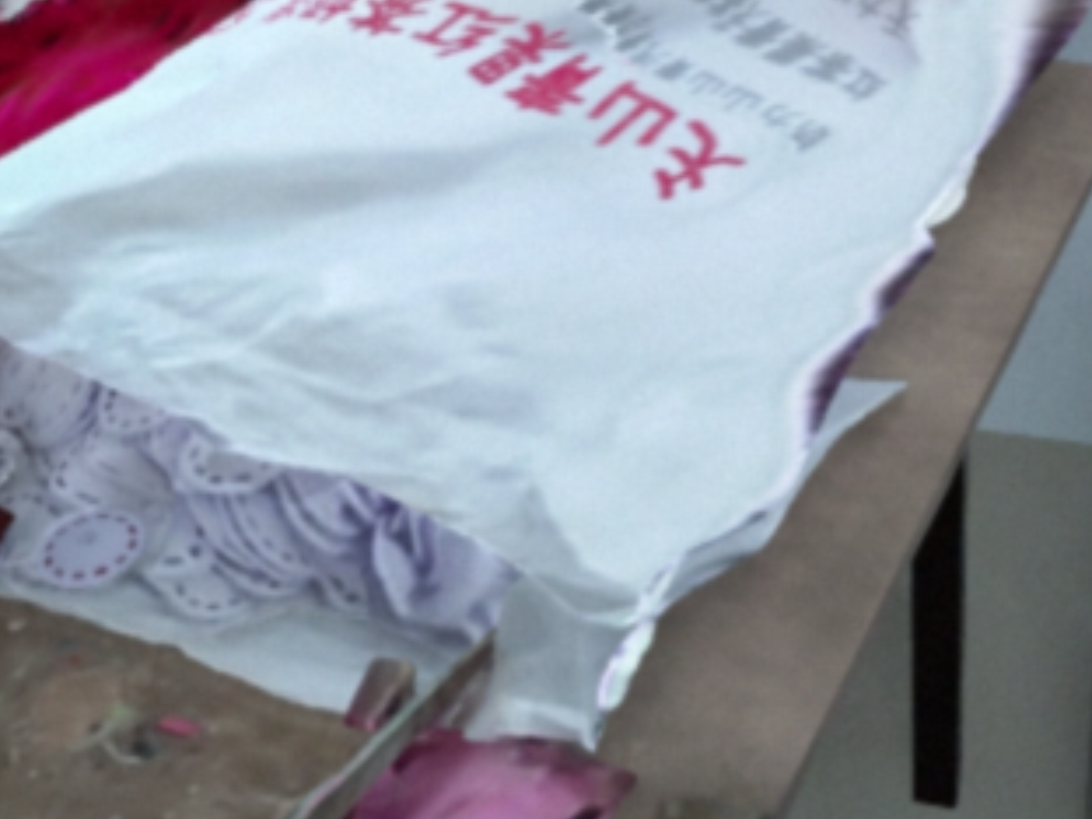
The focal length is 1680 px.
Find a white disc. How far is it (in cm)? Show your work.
Location: (110, 551)
Edges: (38, 549), (142, 549)
Apparent span = 142 − 38 = 104 px
Real span ≈ 5.2 cm
Depth = focal length × real span / apparent span = 1680 × 5.2 / 104 = 84.0 cm
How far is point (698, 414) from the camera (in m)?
0.706
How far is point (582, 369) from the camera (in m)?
0.734
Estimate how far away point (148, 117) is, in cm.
83.4
